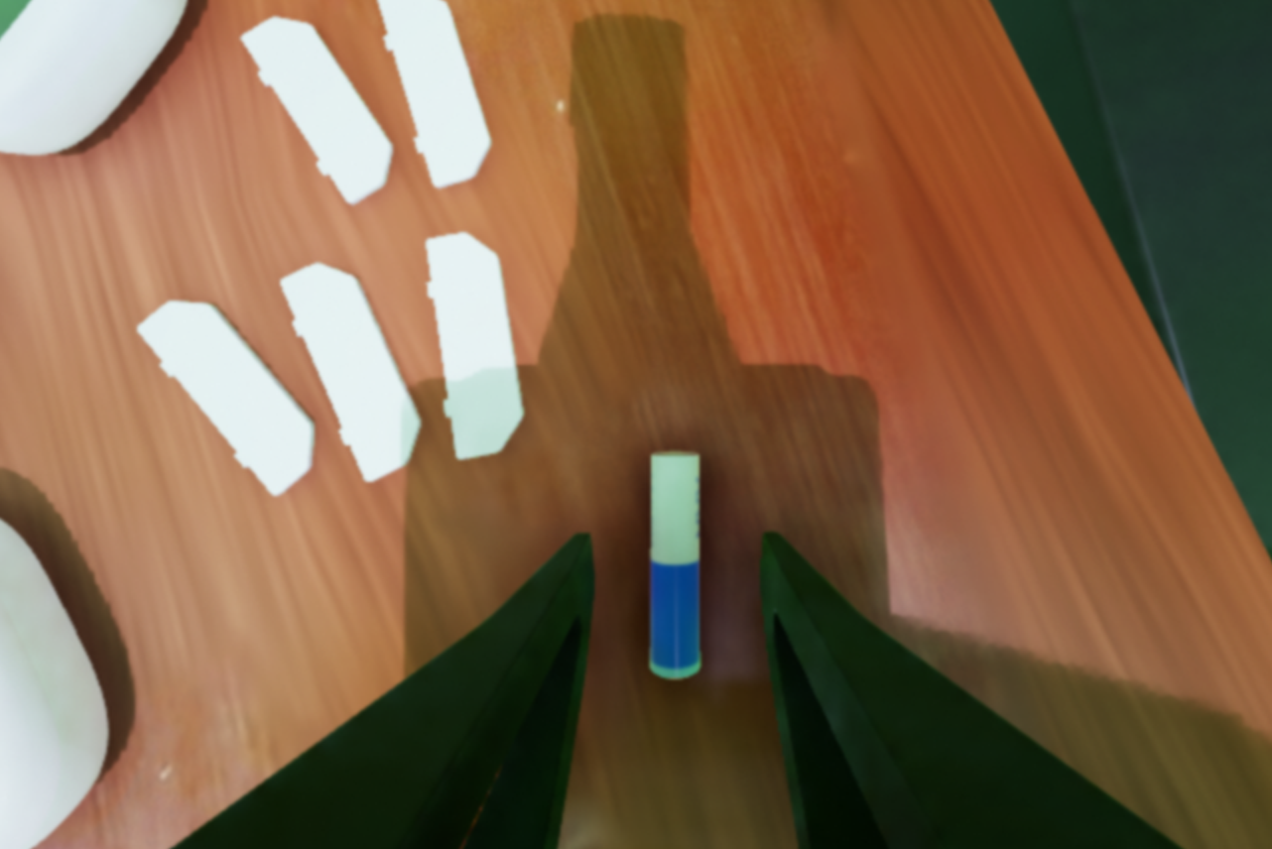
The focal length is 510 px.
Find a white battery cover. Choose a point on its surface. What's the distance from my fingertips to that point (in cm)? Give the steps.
Where the fingertips would meet: at (677, 559), depth ≈ 10.4 cm
White battery cover: at (470, 313), depth ≈ 11.8 cm
Forward = object depth - fingertip depth = 11.8 - 10.4 = 1.4 cm
Right of the fingertips ≈ -4.8 cm
Down from the fingertips ≈ -5.1 cm
Straight-line distance = √(forward² + right² + down²) = √(1.4² + (-4.8)² + (-5.1)²) = 7.1 cm
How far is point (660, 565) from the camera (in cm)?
10.4
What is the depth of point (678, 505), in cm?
10.5
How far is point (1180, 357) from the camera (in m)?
0.192
